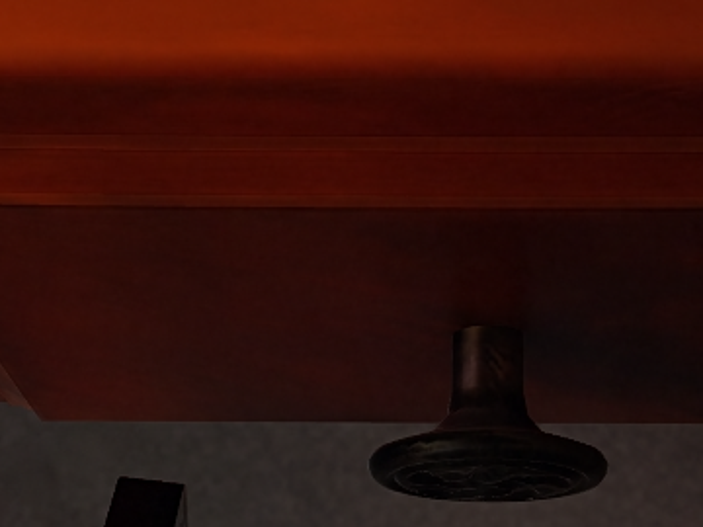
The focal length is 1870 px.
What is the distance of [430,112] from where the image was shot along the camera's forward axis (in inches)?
7.59

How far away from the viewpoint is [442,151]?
197 mm

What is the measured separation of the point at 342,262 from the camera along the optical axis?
220 mm

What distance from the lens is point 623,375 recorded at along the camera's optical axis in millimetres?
270

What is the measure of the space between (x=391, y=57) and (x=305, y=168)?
1.9cm

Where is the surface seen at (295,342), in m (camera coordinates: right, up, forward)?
(-0.008, -0.011, 0.254)

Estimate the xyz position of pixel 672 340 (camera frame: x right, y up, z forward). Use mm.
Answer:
(44, -10, 252)

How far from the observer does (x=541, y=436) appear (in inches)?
9.10

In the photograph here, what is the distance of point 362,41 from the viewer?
18.7cm

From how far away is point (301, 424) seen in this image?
0.920 meters

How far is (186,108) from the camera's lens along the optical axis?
0.193 meters

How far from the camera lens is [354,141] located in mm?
198

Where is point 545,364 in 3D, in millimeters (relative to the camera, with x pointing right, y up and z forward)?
(28, -14, 264)
